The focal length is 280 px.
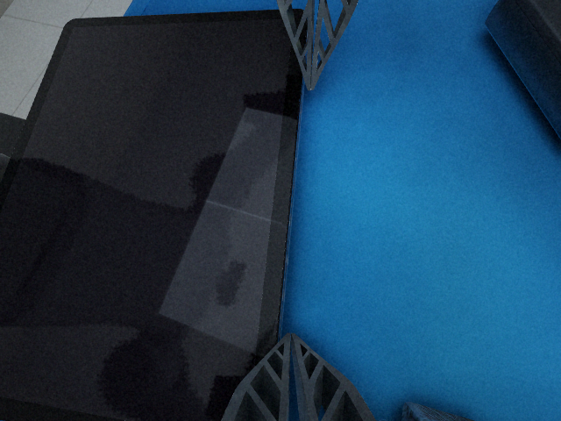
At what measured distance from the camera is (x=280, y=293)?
0.122 meters

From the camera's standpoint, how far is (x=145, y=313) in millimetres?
126

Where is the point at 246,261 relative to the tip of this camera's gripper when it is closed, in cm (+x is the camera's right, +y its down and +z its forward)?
(-2.0, -3.3, 0.4)

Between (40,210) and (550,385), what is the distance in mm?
247

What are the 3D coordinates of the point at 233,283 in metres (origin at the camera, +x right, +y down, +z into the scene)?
(-0.021, 0.033, 0.125)

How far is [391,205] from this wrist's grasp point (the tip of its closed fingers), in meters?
0.078

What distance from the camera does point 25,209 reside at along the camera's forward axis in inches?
5.91

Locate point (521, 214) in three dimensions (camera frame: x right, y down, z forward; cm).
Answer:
(11.1, 0.2, 12.8)

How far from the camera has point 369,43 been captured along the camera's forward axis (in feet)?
0.547

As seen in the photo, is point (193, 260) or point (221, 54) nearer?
point (193, 260)

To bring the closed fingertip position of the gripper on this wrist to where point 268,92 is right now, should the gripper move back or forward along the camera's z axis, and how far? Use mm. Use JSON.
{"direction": "forward", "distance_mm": 29}

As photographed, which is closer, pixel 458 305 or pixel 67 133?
pixel 458 305

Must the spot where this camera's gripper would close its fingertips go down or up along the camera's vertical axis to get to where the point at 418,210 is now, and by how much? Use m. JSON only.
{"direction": "up", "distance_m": 0.056}

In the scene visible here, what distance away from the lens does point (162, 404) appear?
0.114 meters

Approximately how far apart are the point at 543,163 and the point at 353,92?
0.323 ft

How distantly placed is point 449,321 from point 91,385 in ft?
0.513

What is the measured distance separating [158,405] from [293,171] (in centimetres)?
11.7

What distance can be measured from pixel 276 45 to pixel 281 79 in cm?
2.5

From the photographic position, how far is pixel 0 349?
0.425 ft

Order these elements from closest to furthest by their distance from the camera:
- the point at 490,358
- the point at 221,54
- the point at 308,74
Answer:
the point at 490,358 < the point at 308,74 < the point at 221,54

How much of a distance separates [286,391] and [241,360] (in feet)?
0.125

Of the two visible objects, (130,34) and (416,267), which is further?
(130,34)

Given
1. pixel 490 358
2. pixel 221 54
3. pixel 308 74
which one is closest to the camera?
pixel 490 358

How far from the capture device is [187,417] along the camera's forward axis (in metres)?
0.112

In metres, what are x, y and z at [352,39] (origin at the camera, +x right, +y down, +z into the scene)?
(0.044, -0.104, 0.169)

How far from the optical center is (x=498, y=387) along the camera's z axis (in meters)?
0.111

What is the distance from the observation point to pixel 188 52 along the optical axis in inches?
6.62
